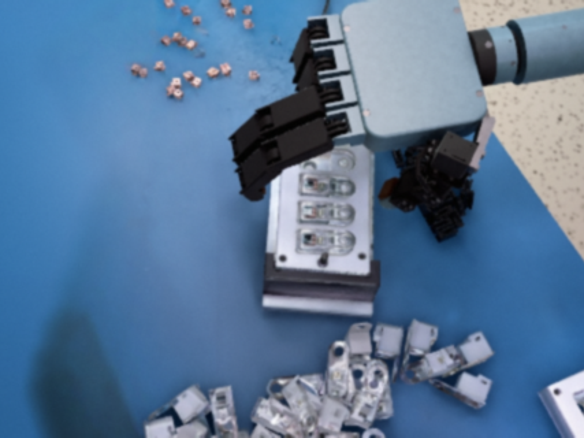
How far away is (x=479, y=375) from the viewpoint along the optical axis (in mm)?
628

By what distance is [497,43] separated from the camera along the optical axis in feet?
1.82

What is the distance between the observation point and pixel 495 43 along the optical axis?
55.5 centimetres

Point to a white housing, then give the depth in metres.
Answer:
[188, 400], 0.605 metres

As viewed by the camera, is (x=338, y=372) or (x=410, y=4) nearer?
(x=410, y=4)

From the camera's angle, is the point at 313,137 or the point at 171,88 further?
the point at 171,88

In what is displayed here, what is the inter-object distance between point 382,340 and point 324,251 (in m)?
0.09

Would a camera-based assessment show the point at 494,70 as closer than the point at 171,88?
Yes

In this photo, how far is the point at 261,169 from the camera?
0.58 m

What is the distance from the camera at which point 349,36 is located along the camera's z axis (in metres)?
0.56

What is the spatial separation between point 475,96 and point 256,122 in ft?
0.53

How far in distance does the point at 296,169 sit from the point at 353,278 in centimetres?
10.7

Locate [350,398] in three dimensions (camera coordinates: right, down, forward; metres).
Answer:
(0.047, 0.143, 0.617)

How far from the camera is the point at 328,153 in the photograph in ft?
2.20

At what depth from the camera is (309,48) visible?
22.71 inches

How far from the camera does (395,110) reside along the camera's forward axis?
1.793 ft

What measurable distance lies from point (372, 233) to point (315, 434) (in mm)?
189

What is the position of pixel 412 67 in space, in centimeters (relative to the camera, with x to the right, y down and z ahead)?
(8.6, -10.8, 55.5)
